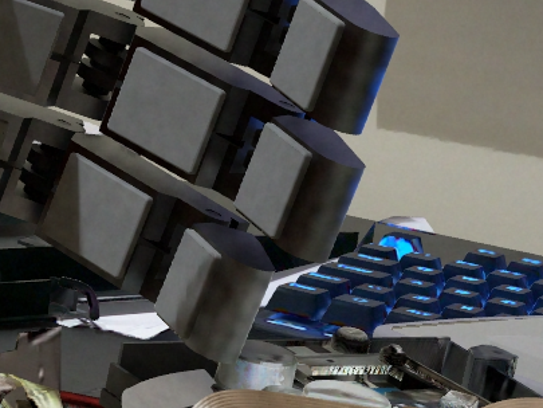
What's the length of the vector from point (149, 116) to point (219, 141) (mm)?
~23 mm

In this picture, how far from the camera is point (39, 86) (mm)?
~733 mm

Work out how far point (185, 265) is from the camera's viewpoint. Answer in mm.
~700 mm

Measure point (507, 371) to point (275, 109), straight line. Answer in mm.
~134 mm

how far away is point (39, 86) from point (132, 243)
Answer in mm.
~54 mm

What's the z-distance of point (507, 371) from the camera (mm)?
~789 mm

What's the camera depth reading for point (219, 141) (mm)?
~716 mm

